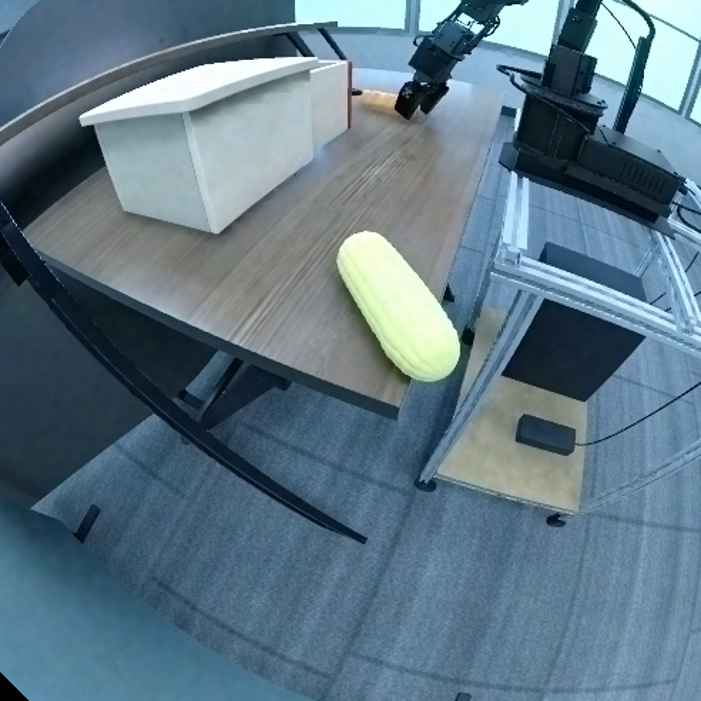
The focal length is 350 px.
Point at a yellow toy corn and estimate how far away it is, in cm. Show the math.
Position in the image: (399, 308)
Edges: (369, 323), (428, 288)
Span in the image = sqrt((428 - 369)^2 + (323 - 288)^2) = 69 px
Physical span: about 3.2 cm
Depth = focal length * physical span / span in the image = 350 * 3.2 / 69 = 16.2 cm
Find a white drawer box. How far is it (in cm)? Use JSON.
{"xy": [230, 111], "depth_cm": 18.9}
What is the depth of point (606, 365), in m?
0.640
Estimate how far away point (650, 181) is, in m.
0.262
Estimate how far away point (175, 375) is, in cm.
84.3
